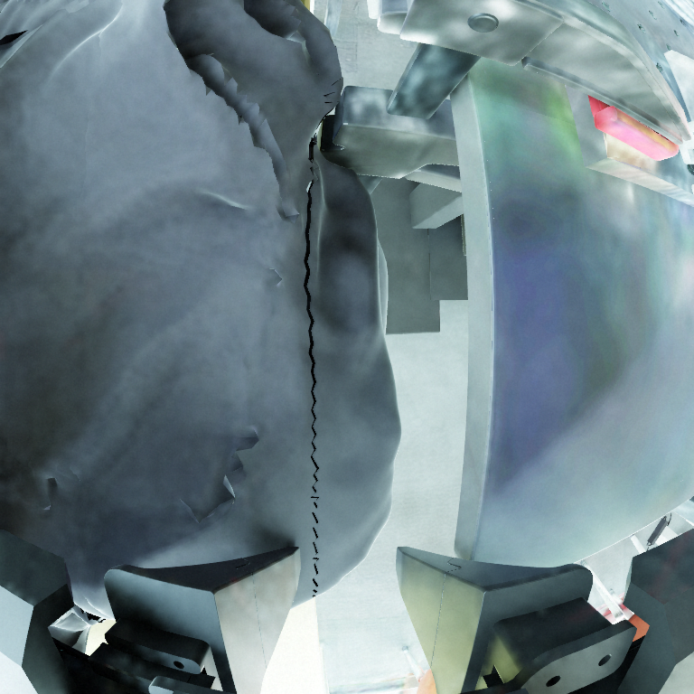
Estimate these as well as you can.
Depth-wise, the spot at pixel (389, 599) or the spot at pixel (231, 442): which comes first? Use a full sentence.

For the spot at pixel (389, 599) versus the spot at pixel (231, 442), closer to the camera is the spot at pixel (231, 442).

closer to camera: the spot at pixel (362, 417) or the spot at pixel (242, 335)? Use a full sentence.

Measured from the camera, the closer of the spot at pixel (362, 417) and the spot at pixel (242, 335) is the spot at pixel (242, 335).

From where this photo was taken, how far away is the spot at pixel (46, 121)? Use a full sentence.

The range from the camera to the spot at pixel (46, 121) is 8.2 centimetres.

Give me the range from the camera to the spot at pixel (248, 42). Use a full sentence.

The camera depth at the spot at pixel (248, 42) is 8.1 centimetres.

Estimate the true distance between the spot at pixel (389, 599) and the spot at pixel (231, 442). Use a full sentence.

Taking depth into account, the spot at pixel (389, 599) and the spot at pixel (231, 442) are 120.3 centimetres apart.

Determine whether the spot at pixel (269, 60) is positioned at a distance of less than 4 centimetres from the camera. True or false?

false

